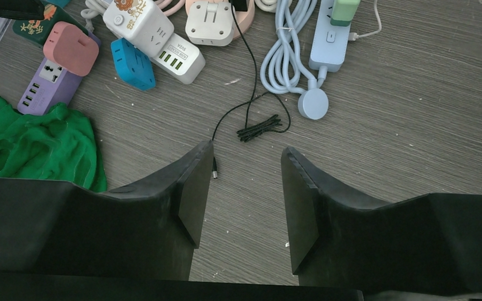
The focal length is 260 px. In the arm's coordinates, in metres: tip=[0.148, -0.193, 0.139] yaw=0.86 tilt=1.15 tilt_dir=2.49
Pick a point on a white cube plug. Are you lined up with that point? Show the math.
White cube plug: pixel (139, 24)
Spot straight below the gripper: (264, 170)
Error right in the image ≈ -0.153 m
Error up in the image ≈ 0.168 m
Image right, in the arm's axes = (cos(yaw), sin(yaw)) = (cos(0.86), sin(0.86)) = (0.652, 0.758)
Image up, in the arm's axes = (-sin(yaw), cos(yaw)) = (-0.758, 0.652)
Move = error right * image right + error up * image up = -0.153 * (0.652, 0.758) + 0.168 * (-0.758, 0.652) = (-0.227, -0.006) m
Target = tip + move = (0.148, -0.193) + (-0.227, -0.006) = (-0.079, -0.199) m
Distance to move = sqrt((-0.227)^2 + (-0.006)^2) = 0.227 m
Lined up (within 0.02 m)? 0.227 >= 0.02, so no
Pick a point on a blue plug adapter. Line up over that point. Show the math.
Blue plug adapter: pixel (130, 69)
Spot straight below the gripper: (264, 170)
Error right in the image ≈ -0.167 m
Error up in the image ≈ 0.116 m
Image right, in the arm's axes = (cos(yaw), sin(yaw)) = (cos(0.86), sin(0.86)) = (0.652, 0.758)
Image up, in the arm's axes = (-sin(yaw), cos(yaw)) = (-0.758, 0.652)
Move = error right * image right + error up * image up = -0.167 * (0.652, 0.758) + 0.116 * (-0.758, 0.652) = (-0.197, -0.051) m
Target = tip + move = (0.148, -0.193) + (-0.197, -0.051) = (-0.049, -0.244) m
Distance to move = sqrt((-0.197)^2 + (-0.051)^2) = 0.203 m
Lined up to begin with (within 0.02 m)? 0.203 >= 0.02, so no
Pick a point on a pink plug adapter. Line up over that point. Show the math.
Pink plug adapter: pixel (70, 54)
Spot straight below the gripper: (264, 170)
Error right in the image ≈ -0.268 m
Error up in the image ≈ 0.148 m
Image right, in the arm's axes = (cos(yaw), sin(yaw)) = (cos(0.86), sin(0.86)) = (0.652, 0.758)
Image up, in the arm's axes = (-sin(yaw), cos(yaw)) = (-0.758, 0.652)
Move = error right * image right + error up * image up = -0.268 * (0.652, 0.758) + 0.148 * (-0.758, 0.652) = (-0.287, -0.107) m
Target = tip + move = (0.148, -0.193) + (-0.287, -0.107) = (-0.139, -0.300) m
Distance to move = sqrt((-0.287)^2 + (-0.107)^2) = 0.306 m
Lined up to begin with (within 0.02 m)? 0.306 >= 0.02, so no
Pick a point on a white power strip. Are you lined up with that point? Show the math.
White power strip: pixel (177, 58)
Spot straight below the gripper: (264, 170)
Error right in the image ≈ -0.126 m
Error up in the image ≈ 0.154 m
Image right, in the arm's axes = (cos(yaw), sin(yaw)) = (cos(0.86), sin(0.86)) = (0.652, 0.758)
Image up, in the arm's axes = (-sin(yaw), cos(yaw)) = (-0.758, 0.652)
Move = error right * image right + error up * image up = -0.126 * (0.652, 0.758) + 0.154 * (-0.758, 0.652) = (-0.199, 0.005) m
Target = tip + move = (0.148, -0.193) + (-0.199, 0.005) = (-0.051, -0.188) m
Distance to move = sqrt((-0.199)^2 + 0.005^2) = 0.199 m
Lined up (within 0.02 m)? 0.199 >= 0.02, so no
